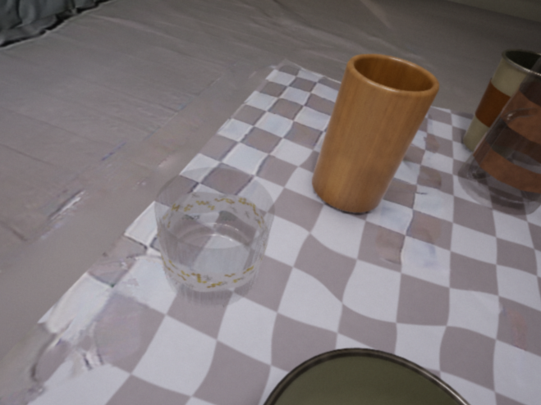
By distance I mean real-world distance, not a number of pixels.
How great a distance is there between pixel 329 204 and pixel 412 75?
5.05 inches

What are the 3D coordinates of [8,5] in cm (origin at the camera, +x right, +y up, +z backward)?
(-49.5, 37.3, -65.1)

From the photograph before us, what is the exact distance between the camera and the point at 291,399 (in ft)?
0.408

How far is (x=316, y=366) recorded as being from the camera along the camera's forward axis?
0.389 feet

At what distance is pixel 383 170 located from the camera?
0.296 metres

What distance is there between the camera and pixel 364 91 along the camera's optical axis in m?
0.258

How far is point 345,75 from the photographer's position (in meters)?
0.276

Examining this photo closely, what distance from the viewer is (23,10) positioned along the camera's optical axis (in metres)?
0.675

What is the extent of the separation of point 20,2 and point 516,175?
0.871 m

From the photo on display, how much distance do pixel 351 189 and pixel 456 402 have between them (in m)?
0.209

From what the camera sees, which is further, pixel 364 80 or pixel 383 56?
pixel 383 56

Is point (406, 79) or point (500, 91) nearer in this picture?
point (406, 79)

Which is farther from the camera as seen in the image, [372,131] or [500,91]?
[500,91]

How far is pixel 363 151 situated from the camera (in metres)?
0.284

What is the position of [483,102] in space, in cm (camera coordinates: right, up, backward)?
(24.8, 11.7, -41.9)

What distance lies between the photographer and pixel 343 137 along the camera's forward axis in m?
0.288

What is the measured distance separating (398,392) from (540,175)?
0.296 meters
